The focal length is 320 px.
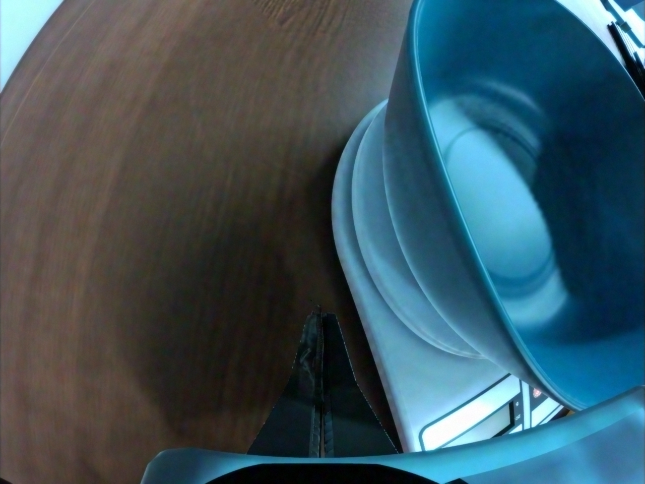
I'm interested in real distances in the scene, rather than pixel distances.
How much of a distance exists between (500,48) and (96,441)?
0.948ft

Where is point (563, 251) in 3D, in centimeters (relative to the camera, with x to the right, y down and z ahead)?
(13.0, 0.5, 13.6)

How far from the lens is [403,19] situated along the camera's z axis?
0.639 ft

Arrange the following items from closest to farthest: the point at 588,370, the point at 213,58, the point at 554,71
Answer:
the point at 588,370 < the point at 554,71 < the point at 213,58

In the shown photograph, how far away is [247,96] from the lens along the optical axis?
0.16 meters

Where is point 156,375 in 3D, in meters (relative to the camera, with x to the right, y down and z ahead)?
(-0.080, 0.064, 0.128)

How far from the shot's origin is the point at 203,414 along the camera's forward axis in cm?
12.9

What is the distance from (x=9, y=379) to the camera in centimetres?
10.6

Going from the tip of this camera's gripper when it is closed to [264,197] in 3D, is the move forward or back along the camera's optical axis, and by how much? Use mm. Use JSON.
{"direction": "forward", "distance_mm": 32}

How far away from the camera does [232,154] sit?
0.502 ft

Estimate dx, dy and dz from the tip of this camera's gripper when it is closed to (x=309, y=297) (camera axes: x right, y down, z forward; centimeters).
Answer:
(-0.6, -0.6, 2.8)

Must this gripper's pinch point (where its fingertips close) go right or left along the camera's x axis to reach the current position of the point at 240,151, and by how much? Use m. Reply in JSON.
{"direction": "left", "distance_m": 0.042}

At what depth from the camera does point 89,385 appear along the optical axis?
4.70 inches

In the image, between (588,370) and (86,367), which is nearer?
(588,370)

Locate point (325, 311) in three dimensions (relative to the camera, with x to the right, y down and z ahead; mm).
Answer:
(2, 33, 149)

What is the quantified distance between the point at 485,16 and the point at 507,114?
5.9 centimetres

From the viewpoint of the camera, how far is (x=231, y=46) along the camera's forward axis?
0.16 metres

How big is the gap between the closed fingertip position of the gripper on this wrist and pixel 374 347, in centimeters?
2.9

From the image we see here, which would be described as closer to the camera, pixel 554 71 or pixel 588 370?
pixel 588 370

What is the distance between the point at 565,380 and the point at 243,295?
13.8 cm

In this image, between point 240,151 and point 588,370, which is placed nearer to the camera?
point 588,370

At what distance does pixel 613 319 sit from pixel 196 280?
20.0 cm

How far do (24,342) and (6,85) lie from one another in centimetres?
18.9

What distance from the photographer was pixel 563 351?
0.336 feet

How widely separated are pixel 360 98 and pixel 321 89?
0.02 meters

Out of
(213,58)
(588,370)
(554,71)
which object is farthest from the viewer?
(213,58)

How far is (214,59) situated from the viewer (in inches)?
6.33
